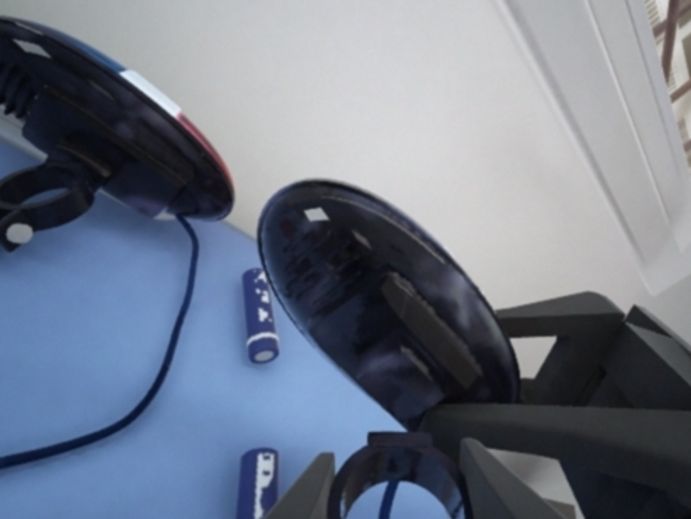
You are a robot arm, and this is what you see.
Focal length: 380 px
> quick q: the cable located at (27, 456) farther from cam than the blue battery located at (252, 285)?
No.
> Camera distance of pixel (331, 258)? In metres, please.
Around 0.100 metres.
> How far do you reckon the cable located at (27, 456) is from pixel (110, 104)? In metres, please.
Around 0.116 metres.
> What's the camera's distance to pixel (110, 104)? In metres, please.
Around 0.149 metres.
